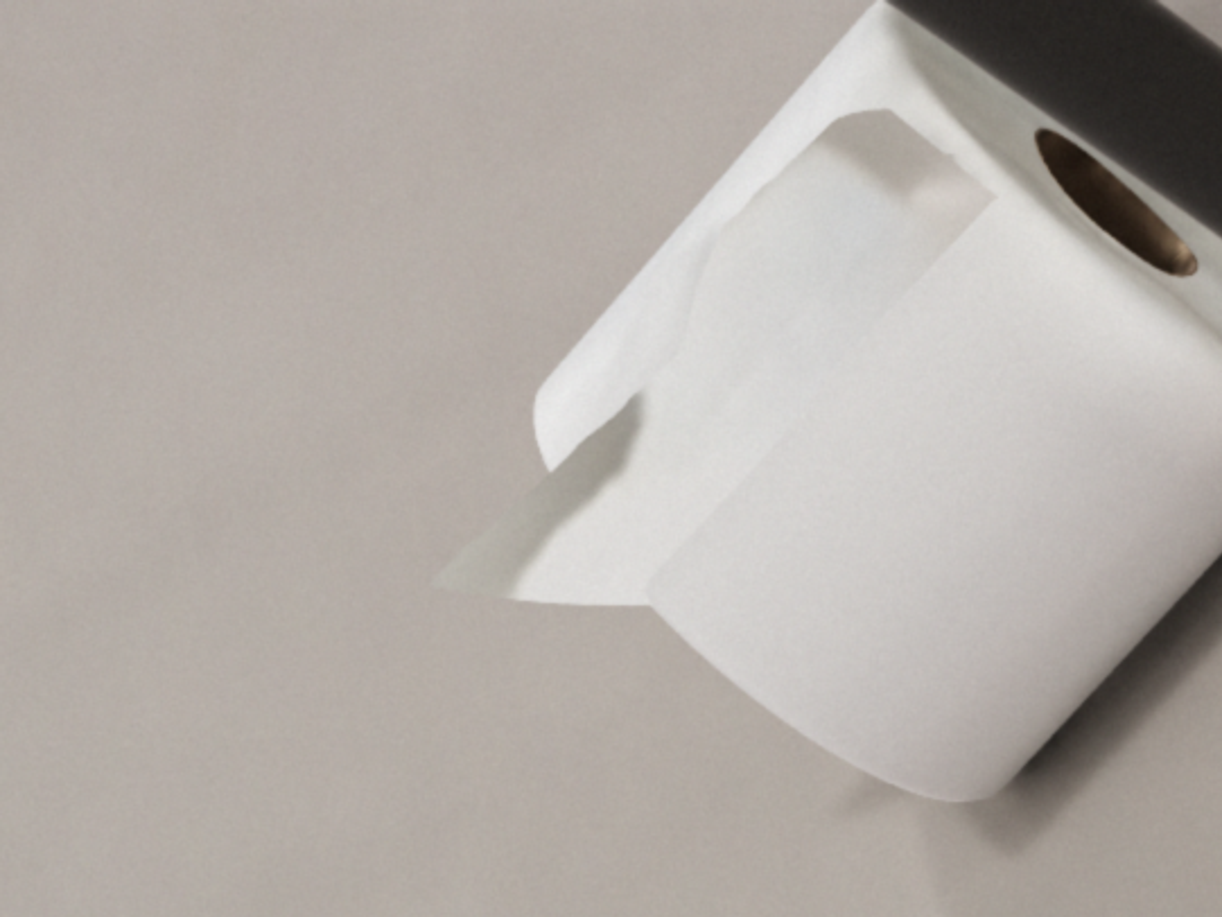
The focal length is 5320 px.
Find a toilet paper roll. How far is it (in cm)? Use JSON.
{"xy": [920, 475], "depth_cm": 94.7}
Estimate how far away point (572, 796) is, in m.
1.153
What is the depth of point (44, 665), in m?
1.404
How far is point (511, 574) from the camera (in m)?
0.965
